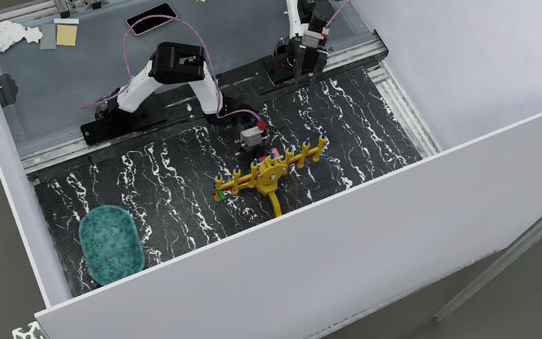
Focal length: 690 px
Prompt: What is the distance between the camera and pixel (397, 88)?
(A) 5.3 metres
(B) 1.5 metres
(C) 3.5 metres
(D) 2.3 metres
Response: (D)

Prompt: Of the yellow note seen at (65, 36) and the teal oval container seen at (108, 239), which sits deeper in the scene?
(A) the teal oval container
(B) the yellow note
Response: (B)

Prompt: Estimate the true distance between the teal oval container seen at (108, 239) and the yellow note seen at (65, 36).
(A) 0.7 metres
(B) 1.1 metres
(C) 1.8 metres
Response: (A)

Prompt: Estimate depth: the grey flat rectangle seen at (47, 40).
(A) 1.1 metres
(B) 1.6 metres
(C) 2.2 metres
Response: (C)

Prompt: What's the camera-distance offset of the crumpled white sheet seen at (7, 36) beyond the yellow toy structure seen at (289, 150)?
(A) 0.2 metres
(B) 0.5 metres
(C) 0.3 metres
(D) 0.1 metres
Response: (C)

